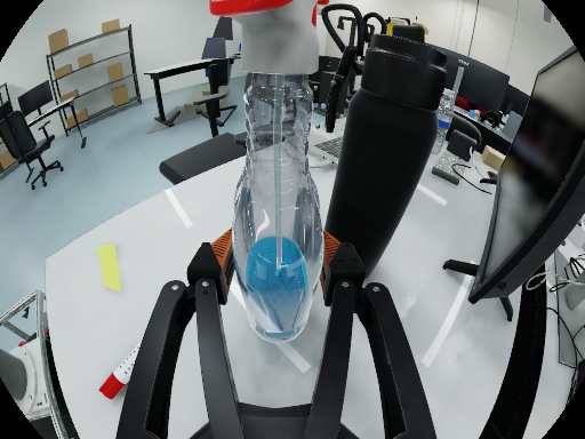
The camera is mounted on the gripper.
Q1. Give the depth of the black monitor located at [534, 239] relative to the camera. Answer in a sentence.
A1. The black monitor located at [534, 239] appears at a camera distance of 12.0 centimeters.

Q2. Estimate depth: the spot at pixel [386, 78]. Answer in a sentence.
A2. Looking through the camera, the spot at pixel [386, 78] is about 12.0 centimeters away.

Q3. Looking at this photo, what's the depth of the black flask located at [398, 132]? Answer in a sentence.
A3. From the lens, the black flask located at [398, 132] is about 13.4 centimeters away.

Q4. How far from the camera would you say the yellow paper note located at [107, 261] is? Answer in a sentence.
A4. Measured from the camera, the yellow paper note located at [107, 261] is 25.6 centimeters away.

